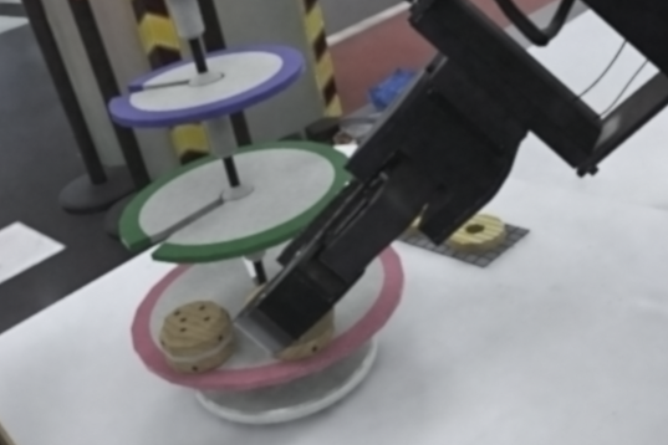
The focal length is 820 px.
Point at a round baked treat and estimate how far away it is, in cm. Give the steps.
Location: (193, 346)
Opposite edges: (163, 349), (233, 325)
Size in the image = √((233 − 163)² + (349 − 325)²) = 74 px
True size ≈ 5.2 cm
Distance from the camera = focal length × true size / size in the image = 820 × 5.2 / 74 = 57.6 cm
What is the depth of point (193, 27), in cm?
55.5
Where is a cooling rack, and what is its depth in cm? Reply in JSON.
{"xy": [482, 257], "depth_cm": 75.2}
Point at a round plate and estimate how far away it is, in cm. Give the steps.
Location: (246, 82)
Opposite edges: (110, 112), (304, 61)
Size in the image = √((304 − 110)² + (112 − 61)²) = 201 px
True size ≈ 13.7 cm
Distance from the camera = focal length × true size / size in the image = 820 × 13.7 / 201 = 55.9 cm
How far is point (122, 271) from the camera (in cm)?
88.9
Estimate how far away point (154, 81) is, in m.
0.604
